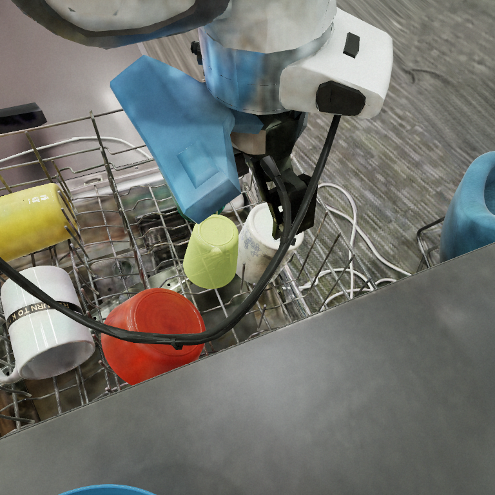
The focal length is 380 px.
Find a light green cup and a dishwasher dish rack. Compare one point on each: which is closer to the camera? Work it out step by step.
Light green cup: at (218, 260), depth ≈ 47.5 cm
Dishwasher dish rack: at (169, 281), depth ≈ 59.1 cm
Depths: 47.5 < 59.1
Closer to the camera: light green cup
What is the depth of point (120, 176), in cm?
66.9
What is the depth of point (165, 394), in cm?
23.7
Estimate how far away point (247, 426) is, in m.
0.231
